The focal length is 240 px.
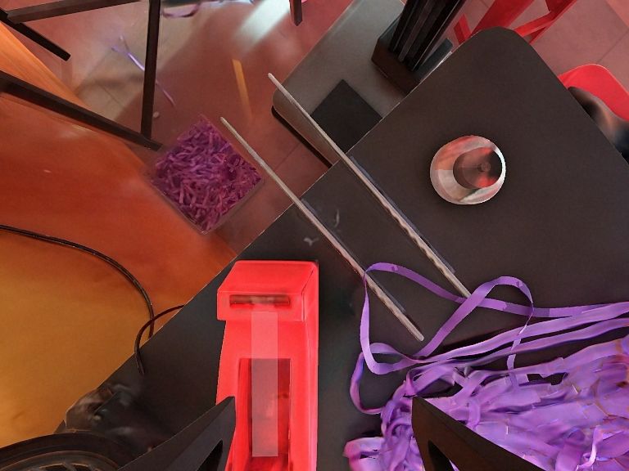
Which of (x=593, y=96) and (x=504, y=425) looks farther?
(x=593, y=96)

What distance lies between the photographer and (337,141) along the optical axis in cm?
71.2

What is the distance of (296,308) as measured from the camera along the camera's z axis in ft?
0.408

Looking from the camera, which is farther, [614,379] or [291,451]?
[614,379]

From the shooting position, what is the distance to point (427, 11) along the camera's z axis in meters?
0.467

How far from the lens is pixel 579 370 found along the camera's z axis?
0.189 m

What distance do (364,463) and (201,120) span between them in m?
0.918

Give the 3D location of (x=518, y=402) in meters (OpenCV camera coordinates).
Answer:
(0.158, 0.129, 0.187)

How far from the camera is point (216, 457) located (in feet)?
0.283

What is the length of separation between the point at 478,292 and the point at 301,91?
2.361 ft

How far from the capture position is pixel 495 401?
0.615 ft

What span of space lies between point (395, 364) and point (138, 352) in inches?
8.12

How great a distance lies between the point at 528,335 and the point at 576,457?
7.3 centimetres

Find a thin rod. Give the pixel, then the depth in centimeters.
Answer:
[334,238], 18.3 centimeters

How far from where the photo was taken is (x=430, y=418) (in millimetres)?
86

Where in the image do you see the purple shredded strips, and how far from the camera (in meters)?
[204,200], 0.781 meters

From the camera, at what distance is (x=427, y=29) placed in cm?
51.1

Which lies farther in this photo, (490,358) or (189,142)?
(189,142)

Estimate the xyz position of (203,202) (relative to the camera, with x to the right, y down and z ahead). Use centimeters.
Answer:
(-35.8, -10.7, 78.0)
